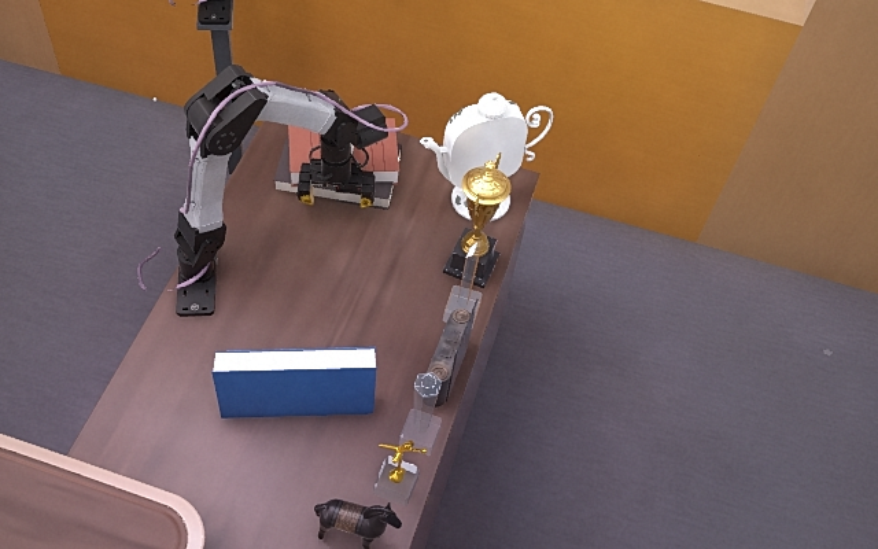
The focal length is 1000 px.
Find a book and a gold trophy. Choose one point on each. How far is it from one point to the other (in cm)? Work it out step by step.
Book: pixel (255, 383), depth: about 166.0 cm
Gold trophy: pixel (482, 184), depth: about 176.6 cm
Gap in the image plane: about 50.8 cm
Depth gap = 176.6 - 166.0 = 10.6 cm
Straight-line distance = sqrt(gap in the image plane^2 + depth gap^2) = sqrt(50.8^2 + 10.6^2) = 51.9 cm
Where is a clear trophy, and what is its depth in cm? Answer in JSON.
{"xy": [419, 431], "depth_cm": 172.1}
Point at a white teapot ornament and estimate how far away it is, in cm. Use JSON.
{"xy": [501, 133], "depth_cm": 190.3}
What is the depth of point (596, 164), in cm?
272.7
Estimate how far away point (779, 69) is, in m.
2.320
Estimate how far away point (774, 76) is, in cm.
233.9
